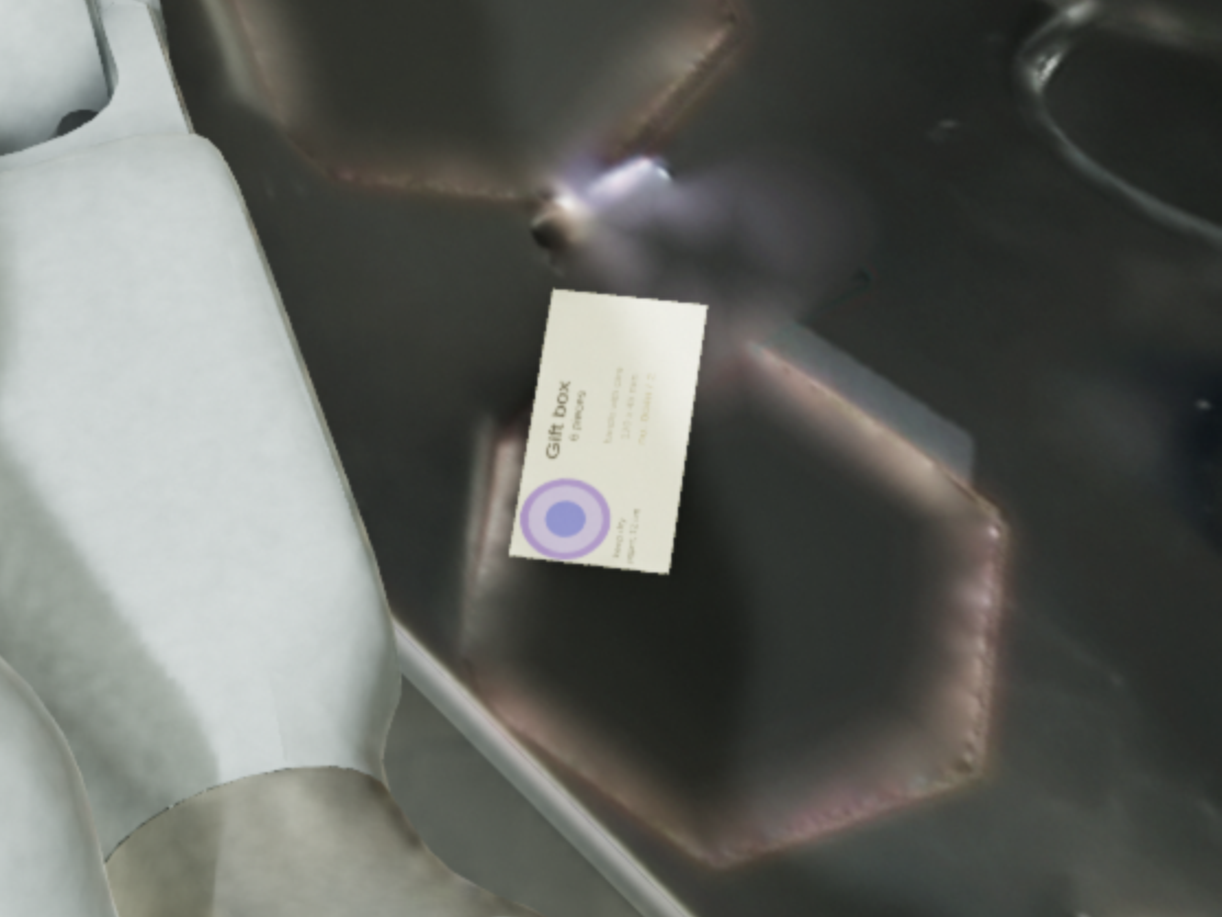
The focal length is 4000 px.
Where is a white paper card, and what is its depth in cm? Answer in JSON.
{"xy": [639, 413], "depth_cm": 121.9}
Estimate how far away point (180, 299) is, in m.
0.942
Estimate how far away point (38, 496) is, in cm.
91.5
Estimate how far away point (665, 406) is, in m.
1.220
